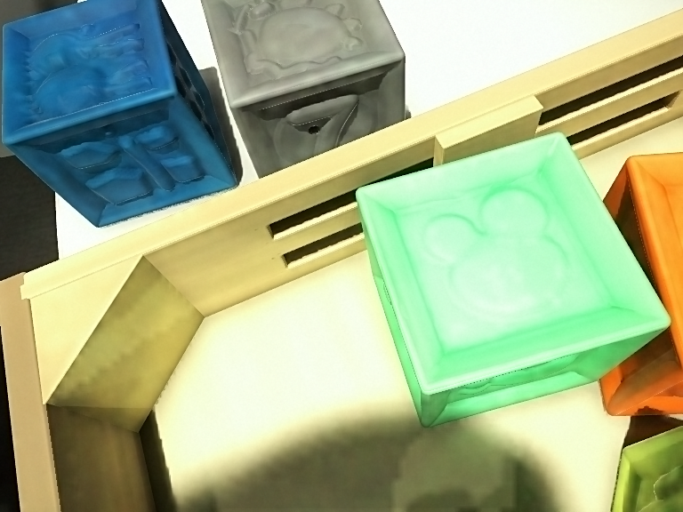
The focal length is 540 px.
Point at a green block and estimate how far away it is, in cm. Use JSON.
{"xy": [473, 309], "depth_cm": 12.1}
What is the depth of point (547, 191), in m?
0.132
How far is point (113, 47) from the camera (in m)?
0.175
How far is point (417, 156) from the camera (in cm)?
14.9
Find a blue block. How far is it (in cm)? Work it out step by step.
Pixel: (80, 67)
Opposite edges: (72, 4), (136, 215)
Span in pixels = √((136 − 72)² + (215 − 4)²) = 220 px
Physical span ≈ 7.4 cm
Distance from the camera = focal length × physical span ÷ span in pixels = 540 × 7.4 ÷ 220 = 18.2 cm
